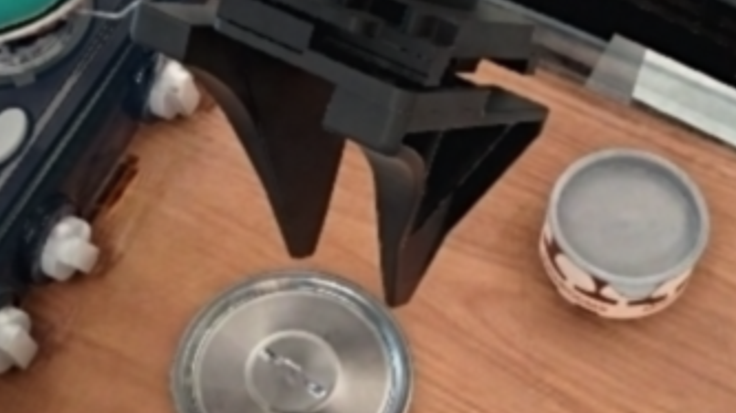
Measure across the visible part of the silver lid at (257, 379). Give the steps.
Physical size ≈ 9.9 cm
Edges: (172, 379), (412, 379)
Size in the image = 412 - 172 = 240 px
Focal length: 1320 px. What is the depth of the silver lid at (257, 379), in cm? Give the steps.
Distance = focal length × physical size / size in the image = 1320 × 9.9 / 240 = 54.5 cm
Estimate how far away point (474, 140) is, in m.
0.392
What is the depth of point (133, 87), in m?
0.581
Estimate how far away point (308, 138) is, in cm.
42.0
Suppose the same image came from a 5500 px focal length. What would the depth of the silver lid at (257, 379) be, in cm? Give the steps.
Distance = focal length × physical size / size in the image = 5500 × 9.9 / 240 = 226.9 cm
